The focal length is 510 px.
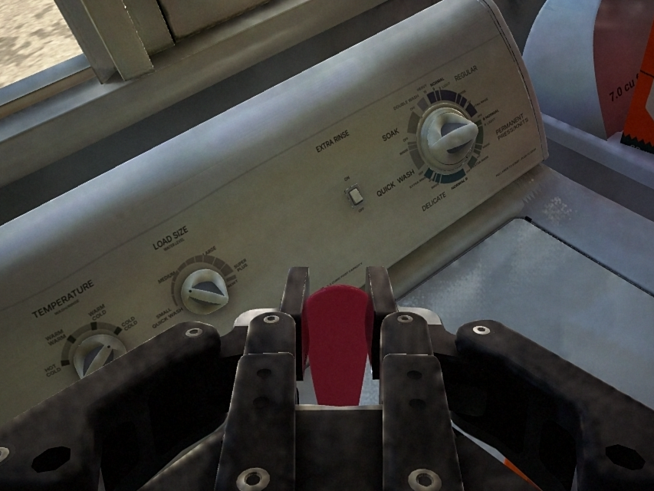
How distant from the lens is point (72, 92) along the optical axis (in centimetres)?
58.1

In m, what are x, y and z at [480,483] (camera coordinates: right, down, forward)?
(0.025, 0.040, 0.084)

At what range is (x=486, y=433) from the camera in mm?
122

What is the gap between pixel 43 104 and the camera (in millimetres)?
573

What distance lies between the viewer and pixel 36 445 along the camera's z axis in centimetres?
8.9

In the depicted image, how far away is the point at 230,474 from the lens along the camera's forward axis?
0.254 ft

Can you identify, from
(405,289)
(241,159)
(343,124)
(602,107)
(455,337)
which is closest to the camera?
(455,337)

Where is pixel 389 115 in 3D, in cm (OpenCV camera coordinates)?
(6.2, -12.8, 49.8)

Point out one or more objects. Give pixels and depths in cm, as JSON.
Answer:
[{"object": "large washer dial", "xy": [428, 136], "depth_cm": 50.6}, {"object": "small washer knob", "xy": [203, 282], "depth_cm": 43.2}]

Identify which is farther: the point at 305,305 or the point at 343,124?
the point at 343,124

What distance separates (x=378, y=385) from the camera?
46.0 centimetres

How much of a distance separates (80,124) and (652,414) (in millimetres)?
601

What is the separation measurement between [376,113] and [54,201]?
298mm

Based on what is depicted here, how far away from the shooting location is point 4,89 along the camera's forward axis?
0.58 meters

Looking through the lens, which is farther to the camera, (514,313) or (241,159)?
(514,313)

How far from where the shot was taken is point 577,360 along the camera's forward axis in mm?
441

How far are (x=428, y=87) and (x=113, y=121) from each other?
355 mm

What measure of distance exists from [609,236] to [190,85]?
1.642ft
